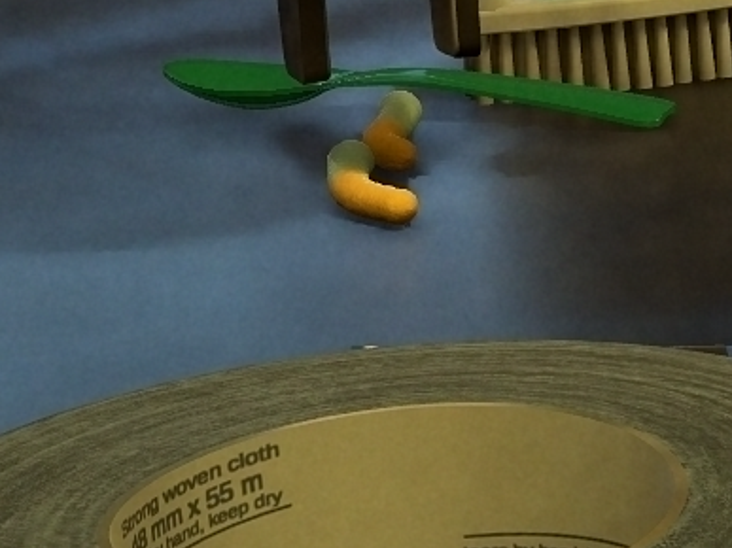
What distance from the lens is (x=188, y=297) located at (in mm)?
663

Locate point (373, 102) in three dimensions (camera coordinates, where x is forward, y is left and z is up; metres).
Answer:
(0.840, -0.002, 0.050)

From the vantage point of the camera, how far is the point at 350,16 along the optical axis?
0.970 m

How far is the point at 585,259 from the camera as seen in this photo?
2.179 feet

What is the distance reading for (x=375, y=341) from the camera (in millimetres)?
618

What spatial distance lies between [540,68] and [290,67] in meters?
0.138

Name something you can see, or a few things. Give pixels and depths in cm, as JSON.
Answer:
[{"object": "green spoon", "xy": [241, 80], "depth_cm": 85.5}, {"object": "gummy worm", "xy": [343, 174], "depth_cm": 72.4}]

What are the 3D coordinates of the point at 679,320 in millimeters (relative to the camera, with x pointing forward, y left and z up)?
(613, -67, -10)

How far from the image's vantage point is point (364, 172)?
0.730 m

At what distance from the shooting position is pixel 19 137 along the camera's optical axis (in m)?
0.836

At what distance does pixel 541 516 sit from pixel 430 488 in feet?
0.057

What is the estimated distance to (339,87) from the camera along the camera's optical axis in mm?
864

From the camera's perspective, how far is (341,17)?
3.175 ft

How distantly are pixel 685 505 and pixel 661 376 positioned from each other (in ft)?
0.185
